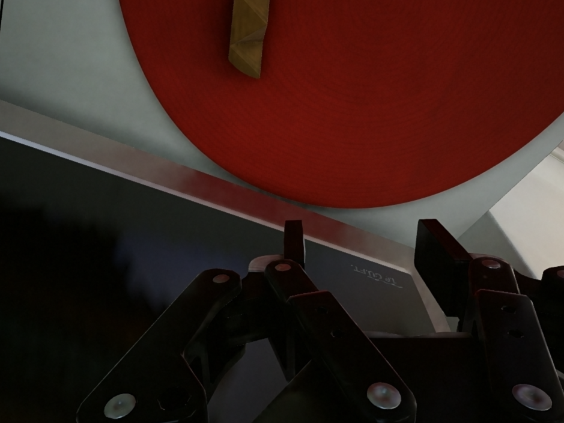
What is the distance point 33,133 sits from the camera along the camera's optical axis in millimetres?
290

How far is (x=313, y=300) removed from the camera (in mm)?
99

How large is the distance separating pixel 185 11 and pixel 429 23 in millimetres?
176

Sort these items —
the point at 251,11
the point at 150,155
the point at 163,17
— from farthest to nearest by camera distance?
the point at 150,155 → the point at 163,17 → the point at 251,11

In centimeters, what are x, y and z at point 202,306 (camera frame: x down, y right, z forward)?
(2.4, -2.1, 10.5)

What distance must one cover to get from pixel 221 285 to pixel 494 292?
7.1 centimetres

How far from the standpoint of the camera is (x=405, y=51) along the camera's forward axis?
0.32 m

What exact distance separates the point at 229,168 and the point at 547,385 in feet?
1.05

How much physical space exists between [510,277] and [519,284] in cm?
1.0

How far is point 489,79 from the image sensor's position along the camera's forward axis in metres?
0.33

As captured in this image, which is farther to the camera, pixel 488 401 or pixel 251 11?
pixel 251 11

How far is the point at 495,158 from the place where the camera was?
375 mm

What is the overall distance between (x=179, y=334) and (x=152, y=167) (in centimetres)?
24.7

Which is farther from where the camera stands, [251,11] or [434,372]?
[251,11]

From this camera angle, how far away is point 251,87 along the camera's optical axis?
32.7cm

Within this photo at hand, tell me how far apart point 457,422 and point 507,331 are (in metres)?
0.02

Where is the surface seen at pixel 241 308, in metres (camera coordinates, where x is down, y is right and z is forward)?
(0.028, -0.012, 0.118)

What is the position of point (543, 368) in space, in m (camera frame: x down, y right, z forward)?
(0.029, 0.049, 0.077)

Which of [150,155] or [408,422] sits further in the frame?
[150,155]

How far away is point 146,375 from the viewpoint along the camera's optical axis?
8.3cm

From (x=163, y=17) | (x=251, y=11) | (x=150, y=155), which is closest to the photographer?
(x=251, y=11)

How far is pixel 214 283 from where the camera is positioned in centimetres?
11.6

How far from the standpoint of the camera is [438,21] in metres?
0.30
